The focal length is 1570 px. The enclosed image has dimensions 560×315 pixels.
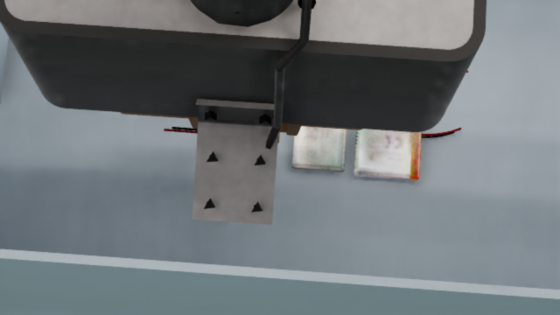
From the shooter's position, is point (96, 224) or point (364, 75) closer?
point (364, 75)

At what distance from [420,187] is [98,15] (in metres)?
0.231

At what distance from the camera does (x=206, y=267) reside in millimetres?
504

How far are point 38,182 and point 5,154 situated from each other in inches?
0.73

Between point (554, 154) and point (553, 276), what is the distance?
0.051 metres

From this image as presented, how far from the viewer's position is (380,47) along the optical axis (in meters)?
0.454

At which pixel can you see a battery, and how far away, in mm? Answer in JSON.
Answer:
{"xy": [381, 147], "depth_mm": 651}

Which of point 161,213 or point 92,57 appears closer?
point 92,57

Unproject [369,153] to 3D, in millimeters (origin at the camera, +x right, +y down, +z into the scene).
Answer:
(37, -2, 650)

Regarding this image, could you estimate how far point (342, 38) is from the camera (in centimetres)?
45.4

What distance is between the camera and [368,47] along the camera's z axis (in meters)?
0.454

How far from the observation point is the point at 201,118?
1.716 ft

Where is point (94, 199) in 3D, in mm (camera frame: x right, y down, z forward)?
(-76, 18, 649)

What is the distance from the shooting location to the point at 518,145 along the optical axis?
0.655 m

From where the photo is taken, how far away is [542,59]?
26.17 inches

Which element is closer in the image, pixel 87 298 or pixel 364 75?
pixel 364 75

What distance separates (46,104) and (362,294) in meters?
0.198

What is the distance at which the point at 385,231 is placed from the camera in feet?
2.120
